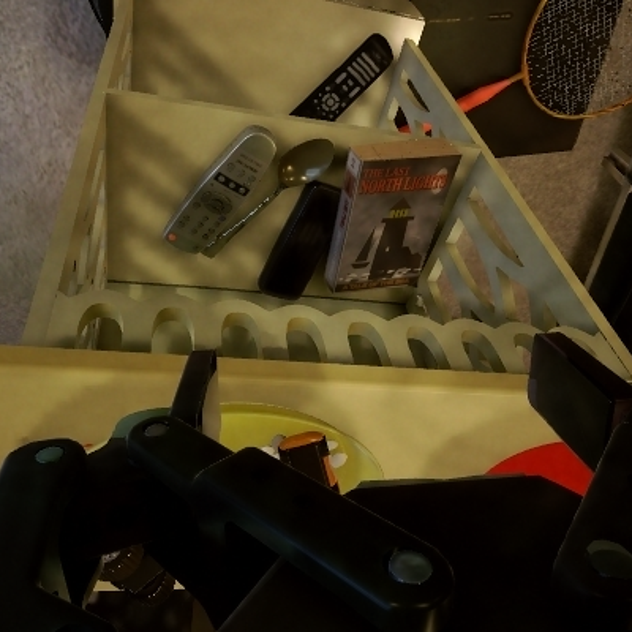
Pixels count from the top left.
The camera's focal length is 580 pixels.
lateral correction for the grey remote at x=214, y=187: Left.
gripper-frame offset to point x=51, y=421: Left: 137 mm; down: 82 mm; forward: 107 mm.
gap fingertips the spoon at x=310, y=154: 437 mm.
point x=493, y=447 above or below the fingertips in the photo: Below.
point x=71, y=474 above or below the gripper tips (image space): Below.
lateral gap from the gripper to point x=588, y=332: Right: 213 mm.
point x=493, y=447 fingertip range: 225 mm.
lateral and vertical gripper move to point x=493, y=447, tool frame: Right: 111 mm; down: 133 mm.
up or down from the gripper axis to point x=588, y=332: Down.
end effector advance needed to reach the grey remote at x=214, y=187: 427 mm.
